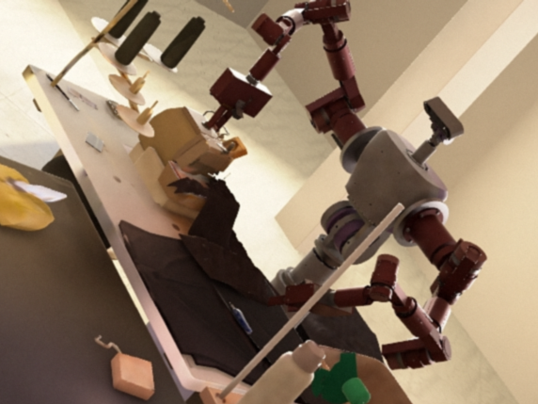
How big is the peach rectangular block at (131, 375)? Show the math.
Actual size ≈ 9.3 cm
Edge pixels: (112, 369), (153, 382)
Size in pixels = sqrt((153 - 112)^2 + (382 - 369)^2) = 43 px
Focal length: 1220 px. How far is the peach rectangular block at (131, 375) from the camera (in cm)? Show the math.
Depth = focal length * actual size / size in pixels = 1220 * 9.3 / 43 = 263.9 cm
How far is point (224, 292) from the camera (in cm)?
317.3
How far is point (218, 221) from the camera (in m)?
3.369
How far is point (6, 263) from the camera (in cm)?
262.3
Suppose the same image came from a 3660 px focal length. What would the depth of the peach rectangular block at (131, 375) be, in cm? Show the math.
Depth = focal length * actual size / size in pixels = 3660 * 9.3 / 43 = 791.6 cm
